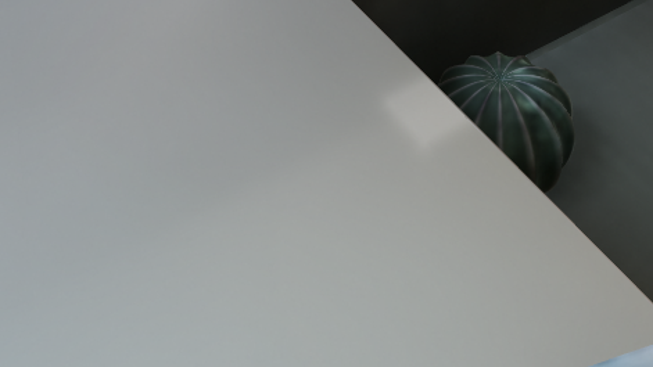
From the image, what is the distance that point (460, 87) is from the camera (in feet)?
2.677

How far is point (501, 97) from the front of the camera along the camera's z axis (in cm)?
80.4

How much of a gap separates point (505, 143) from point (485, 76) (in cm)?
4.6

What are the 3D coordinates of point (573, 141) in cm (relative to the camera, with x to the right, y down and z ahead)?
(15.9, -2.7, 83.7)

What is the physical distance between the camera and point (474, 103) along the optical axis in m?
0.807

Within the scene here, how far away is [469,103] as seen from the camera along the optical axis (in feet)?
2.651

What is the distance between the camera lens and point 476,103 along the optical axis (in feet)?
2.647

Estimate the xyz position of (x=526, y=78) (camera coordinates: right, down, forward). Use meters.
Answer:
(0.125, -0.066, 0.814)

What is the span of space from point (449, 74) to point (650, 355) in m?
0.435

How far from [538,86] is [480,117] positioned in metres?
0.044

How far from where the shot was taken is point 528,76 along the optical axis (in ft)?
2.675

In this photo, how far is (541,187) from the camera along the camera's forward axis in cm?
84.1

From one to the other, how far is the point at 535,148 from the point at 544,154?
0.034 feet

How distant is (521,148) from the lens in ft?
2.638

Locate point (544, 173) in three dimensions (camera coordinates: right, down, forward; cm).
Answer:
(13.9, -0.6, 82.7)

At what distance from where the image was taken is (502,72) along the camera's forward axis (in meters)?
0.817

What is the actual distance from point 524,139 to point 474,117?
34mm

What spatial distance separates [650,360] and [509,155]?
0.390 meters
